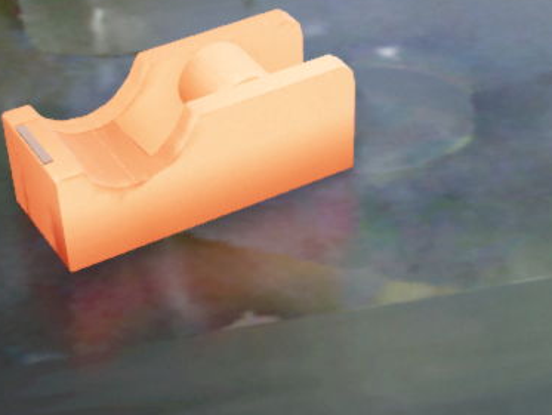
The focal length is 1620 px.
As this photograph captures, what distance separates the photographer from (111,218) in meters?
0.461

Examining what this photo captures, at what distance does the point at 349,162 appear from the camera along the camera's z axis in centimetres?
50.0

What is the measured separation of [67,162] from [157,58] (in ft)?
0.161

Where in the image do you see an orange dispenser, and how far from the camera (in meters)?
[154, 108], 0.488 meters

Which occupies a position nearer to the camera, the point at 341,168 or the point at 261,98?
the point at 261,98

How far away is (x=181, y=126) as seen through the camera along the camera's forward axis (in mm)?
463

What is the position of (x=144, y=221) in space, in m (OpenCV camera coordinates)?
(-0.038, 0.004, 0.469)

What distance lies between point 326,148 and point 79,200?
82mm

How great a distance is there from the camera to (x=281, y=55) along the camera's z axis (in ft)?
1.649

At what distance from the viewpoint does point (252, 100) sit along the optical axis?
1.525 ft

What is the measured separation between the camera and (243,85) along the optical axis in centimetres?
46.9

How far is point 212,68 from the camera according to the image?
1.562 ft

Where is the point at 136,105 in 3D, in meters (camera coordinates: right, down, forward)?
(-0.041, -0.030, 0.484)

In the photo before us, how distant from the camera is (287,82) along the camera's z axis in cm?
47.0

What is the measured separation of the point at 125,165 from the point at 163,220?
0.020m

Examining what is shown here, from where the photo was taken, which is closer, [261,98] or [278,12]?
[261,98]
